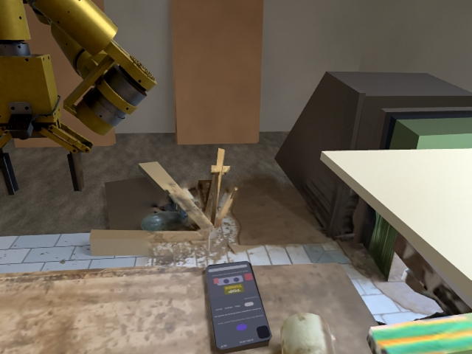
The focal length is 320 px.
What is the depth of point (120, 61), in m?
0.545
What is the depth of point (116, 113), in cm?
58.2
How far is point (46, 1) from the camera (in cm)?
45.6
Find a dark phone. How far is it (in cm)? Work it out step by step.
Location: (239, 324)
Endpoints: (210, 310), (262, 303)
Size in pixels = √((262 - 210)² + (310 - 303)²) = 52 px
Physical size ≈ 8.1 cm
Depth = focal length · physical size / size in pixels = 320 · 8.1 / 52 = 49.8 cm
